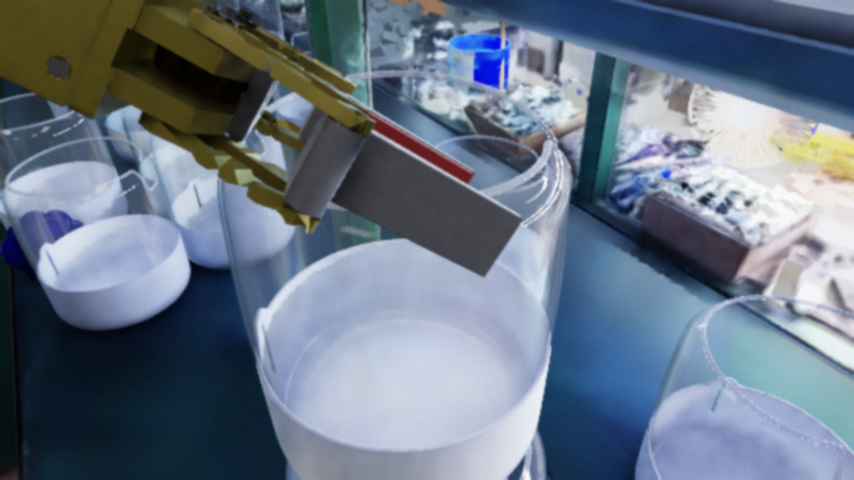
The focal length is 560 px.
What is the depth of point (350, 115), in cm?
13.4
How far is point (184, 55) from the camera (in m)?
0.14
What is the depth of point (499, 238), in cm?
18.1
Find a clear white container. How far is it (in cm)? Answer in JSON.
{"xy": [120, 239], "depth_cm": 66.7}
